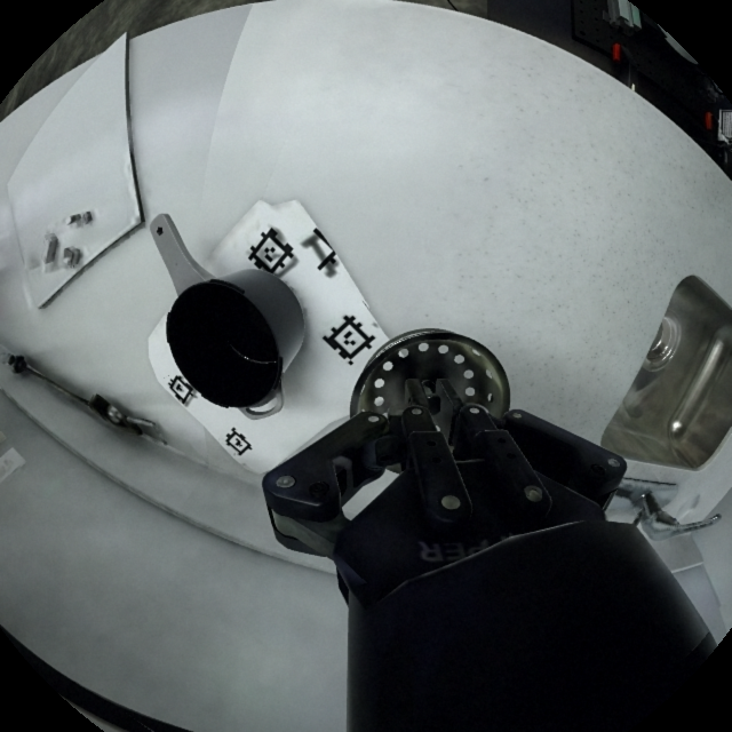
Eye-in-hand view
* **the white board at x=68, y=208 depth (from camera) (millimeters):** 254
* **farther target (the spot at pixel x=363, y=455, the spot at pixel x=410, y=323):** spot at pixel x=410, y=323
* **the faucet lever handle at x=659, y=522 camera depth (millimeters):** 269
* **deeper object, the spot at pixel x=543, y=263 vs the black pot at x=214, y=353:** black pot at x=214, y=353
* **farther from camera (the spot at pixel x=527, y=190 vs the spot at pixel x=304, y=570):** spot at pixel x=304, y=570
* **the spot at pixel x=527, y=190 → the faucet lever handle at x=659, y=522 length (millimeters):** 488
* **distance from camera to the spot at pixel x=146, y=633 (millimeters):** 192
